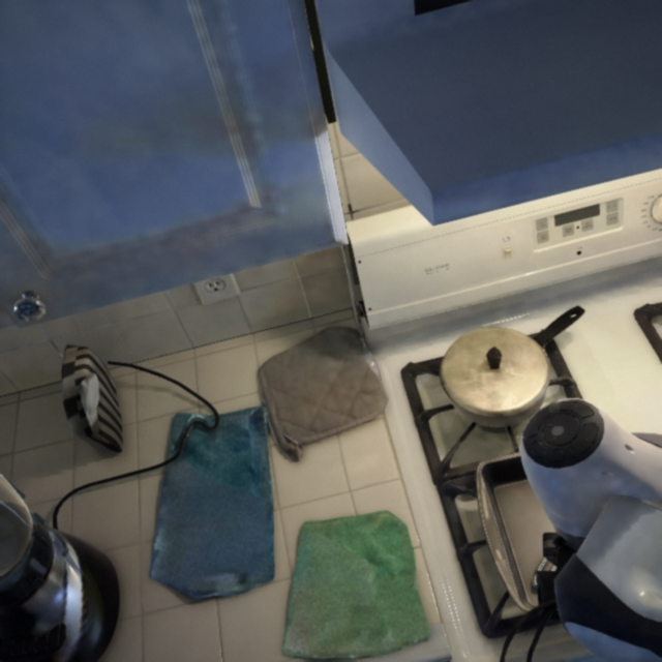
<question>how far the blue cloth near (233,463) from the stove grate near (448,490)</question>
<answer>34.0 centimetres</answer>
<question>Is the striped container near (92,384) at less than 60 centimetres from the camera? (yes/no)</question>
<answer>No</answer>
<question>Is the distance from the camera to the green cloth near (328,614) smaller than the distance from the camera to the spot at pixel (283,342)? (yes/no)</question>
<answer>Yes</answer>
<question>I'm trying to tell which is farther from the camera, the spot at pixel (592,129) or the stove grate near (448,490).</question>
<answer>The stove grate near (448,490)</answer>
